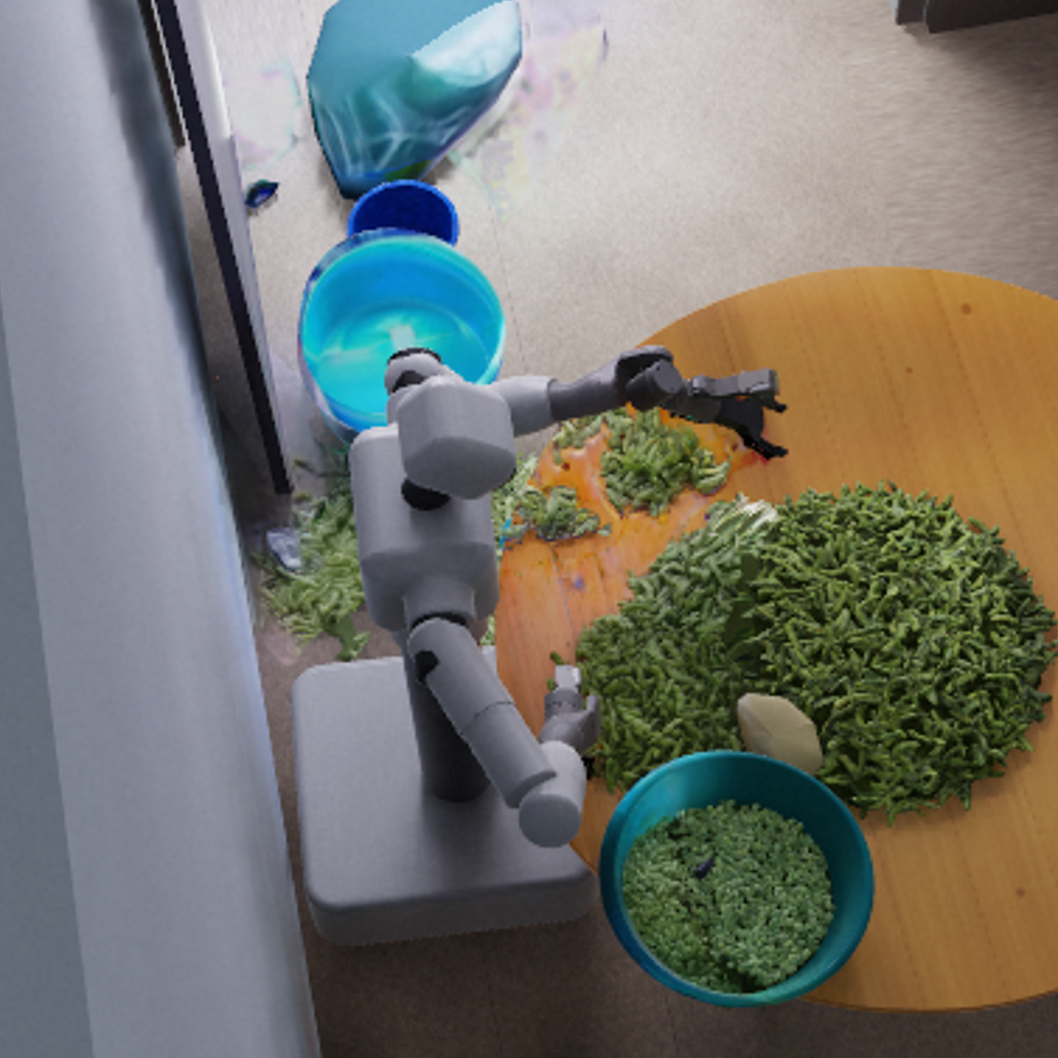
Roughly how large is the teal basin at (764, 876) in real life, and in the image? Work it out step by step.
True span ≈ 41.8 cm
Edge pixels: (603, 835), (866, 923)
Apparent span = √((866 − 603)² + (923 − 835)²) = 277 px
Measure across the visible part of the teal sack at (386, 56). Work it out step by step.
True span ≈ 41.0 cm
Edge pixels: (334, 4), (465, 135)
Apparent span = √((465 − 334)² + (135 − 4)²) = 185 px
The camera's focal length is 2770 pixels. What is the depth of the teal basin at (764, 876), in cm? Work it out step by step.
Distance from the camera = focal length × true span ÷ apparent span = 2770 × 41.8 ÷ 277 = 418.0 cm
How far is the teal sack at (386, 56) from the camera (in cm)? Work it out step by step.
Distance from the camera = focal length × true span ÷ apparent span = 2770 × 41.0 ÷ 185 = 613.9 cm
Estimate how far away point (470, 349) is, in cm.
560.8
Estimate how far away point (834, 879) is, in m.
4.279
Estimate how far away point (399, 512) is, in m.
3.986
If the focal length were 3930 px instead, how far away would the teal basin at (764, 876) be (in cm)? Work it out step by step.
Distance from the camera = focal length × true span ÷ apparent span = 3930 × 41.8 ÷ 277 = 593.0 cm
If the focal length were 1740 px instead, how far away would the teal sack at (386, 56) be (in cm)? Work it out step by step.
Distance from the camera = focal length × true span ÷ apparent span = 1740 × 41.0 ÷ 185 = 385.6 cm
